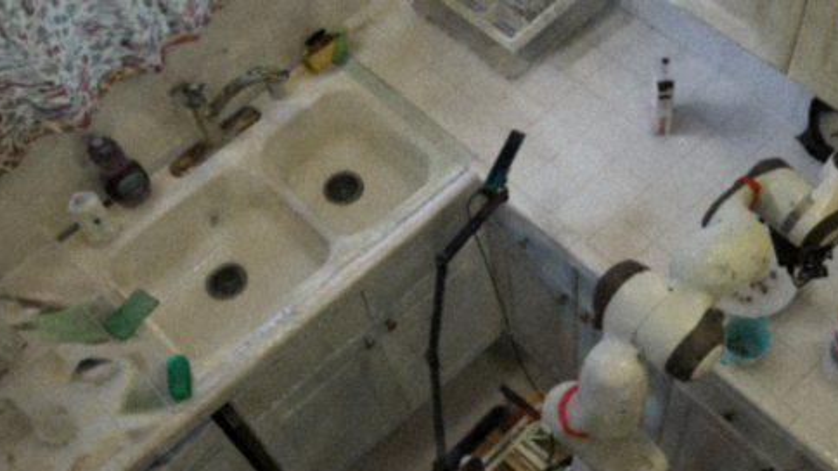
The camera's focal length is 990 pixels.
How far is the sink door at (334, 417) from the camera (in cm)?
267.2
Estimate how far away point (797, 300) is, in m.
2.152
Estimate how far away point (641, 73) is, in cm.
248.6
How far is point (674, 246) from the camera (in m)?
2.249
